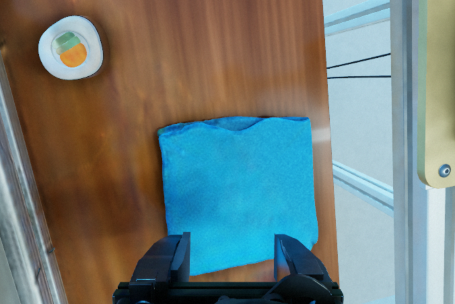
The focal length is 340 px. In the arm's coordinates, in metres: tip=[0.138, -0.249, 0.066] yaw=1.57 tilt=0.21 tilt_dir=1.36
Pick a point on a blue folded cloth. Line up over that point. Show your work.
Blue folded cloth: at (215, 187)
Spot straight below the gripper: (219, 221)
Offset right in the picture ≈ -0.002 m
Offset up in the picture ≈ 0.025 m
Picture right, in the arm's axes = (cos(yaw), sin(yaw)) = (cos(1.57), sin(1.57)) = (0.001, 1.000)
Picture up, in the arm's axes = (-sin(yaw), cos(yaw)) = (-1.000, 0.001)
Move = offset right × picture right + offset up × picture up = -0.002 × (0.001, 1.000) + 0.025 × (-1.000, 0.001) = (-0.025, -0.002) m
Goal = tip + move = (0.138, -0.249) + (-0.025, -0.002) = (0.113, -0.251) m
Distance to move = √((-0.025)² + (-0.002)²) = 0.025 m
Lined up before the move (within 0.02 m)? 0.025 ≥ 0.02, so no
